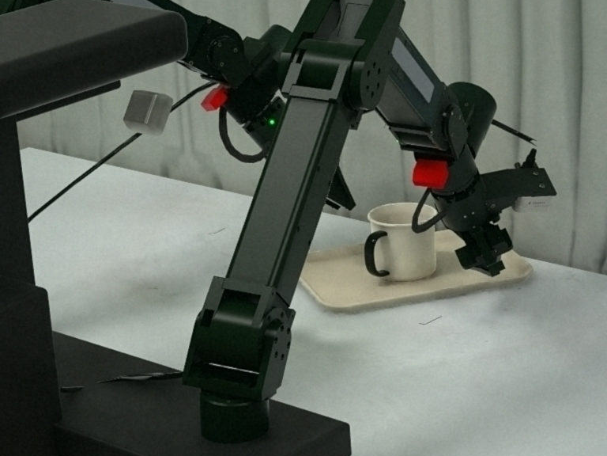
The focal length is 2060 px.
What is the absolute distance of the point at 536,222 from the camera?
2411mm

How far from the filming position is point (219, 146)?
2.73 metres

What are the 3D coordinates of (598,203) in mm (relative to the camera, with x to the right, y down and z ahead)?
(336, -27, 2342)

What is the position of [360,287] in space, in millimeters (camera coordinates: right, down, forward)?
(66, 68, 2360)

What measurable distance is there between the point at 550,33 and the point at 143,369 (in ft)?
2.15

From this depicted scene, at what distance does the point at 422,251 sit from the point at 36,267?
0.48 metres

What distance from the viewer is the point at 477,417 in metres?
2.01

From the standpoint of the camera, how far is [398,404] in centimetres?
205.5

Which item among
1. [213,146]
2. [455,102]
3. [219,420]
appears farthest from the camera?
[213,146]

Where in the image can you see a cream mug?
[414, 260]

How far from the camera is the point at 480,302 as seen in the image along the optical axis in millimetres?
2299

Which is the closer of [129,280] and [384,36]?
[384,36]

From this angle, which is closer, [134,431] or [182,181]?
[134,431]

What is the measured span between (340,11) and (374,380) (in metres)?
0.40

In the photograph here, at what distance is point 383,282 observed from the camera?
2.37 meters

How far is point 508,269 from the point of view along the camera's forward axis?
2.38m

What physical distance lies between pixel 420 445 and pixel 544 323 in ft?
1.06

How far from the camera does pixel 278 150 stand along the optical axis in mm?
1860
